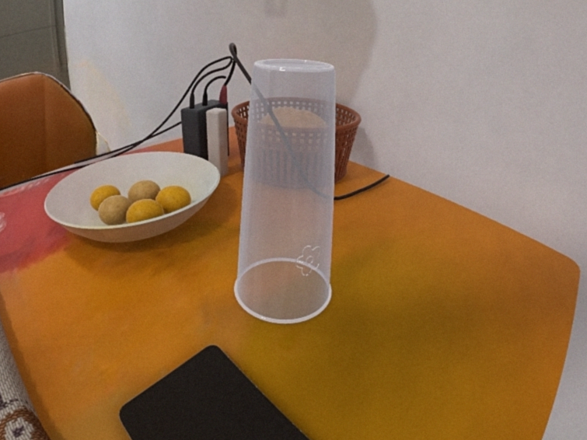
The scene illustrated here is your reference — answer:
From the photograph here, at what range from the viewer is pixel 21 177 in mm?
625

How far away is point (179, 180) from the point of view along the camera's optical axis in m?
0.441

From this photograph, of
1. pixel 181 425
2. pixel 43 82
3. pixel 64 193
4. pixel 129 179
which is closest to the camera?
pixel 181 425

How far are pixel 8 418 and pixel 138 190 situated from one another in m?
0.271

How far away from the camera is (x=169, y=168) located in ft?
1.481

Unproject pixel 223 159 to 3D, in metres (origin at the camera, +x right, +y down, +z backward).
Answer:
(-0.090, -0.078, -0.470)

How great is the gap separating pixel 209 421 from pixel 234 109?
393 millimetres

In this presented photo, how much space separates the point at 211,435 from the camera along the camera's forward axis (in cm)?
17.6

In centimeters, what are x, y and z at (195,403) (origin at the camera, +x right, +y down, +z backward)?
(-5.6, 10.7, -19.3)

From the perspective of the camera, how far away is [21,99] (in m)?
0.616

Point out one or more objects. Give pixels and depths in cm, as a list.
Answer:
- black phone (194, 433): 17.6 cm
- white charger block (214, 118): 43.6 cm
- frosted plastic cup (267, 261): 24.6 cm

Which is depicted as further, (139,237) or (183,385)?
(139,237)

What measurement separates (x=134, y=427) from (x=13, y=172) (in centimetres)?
69.6

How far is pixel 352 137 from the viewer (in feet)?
1.507

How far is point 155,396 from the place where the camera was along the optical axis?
7.59 inches

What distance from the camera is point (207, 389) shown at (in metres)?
0.202

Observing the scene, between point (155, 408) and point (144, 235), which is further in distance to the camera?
point (144, 235)

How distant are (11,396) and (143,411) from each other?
0.087 m
